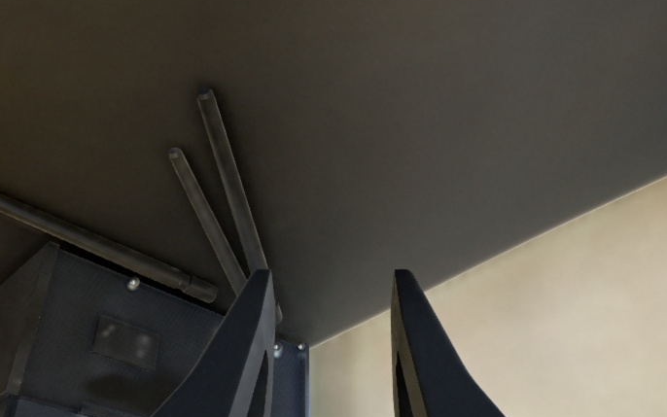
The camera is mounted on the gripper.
Depth to the spot at (368, 187), please. Give it in inches. A rough figure will do. Answer in JSON. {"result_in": 14}
which of the thin dark rod at pixel (215, 139) and the spot at (102, 228) does the camera see from farther away
Answer in JSON. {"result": "spot at (102, 228)"}
From the camera's point of view, is the spot at (519, 19) more than 20 inches away? Answer in JSON. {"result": false}
Give the depth of the spot at (521, 65) relative to the camera. Give it in inches. A rough figure will do. Answer in JSON. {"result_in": 12}
Which object, the spot at (287, 186) or the spot at (344, 69), has more distance to the camera? Answer in JSON. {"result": "spot at (287, 186)"}
Camera distance of the spot at (525, 221)? Give it in inches. A rough figure will do. Answer in JSON. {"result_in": 15}
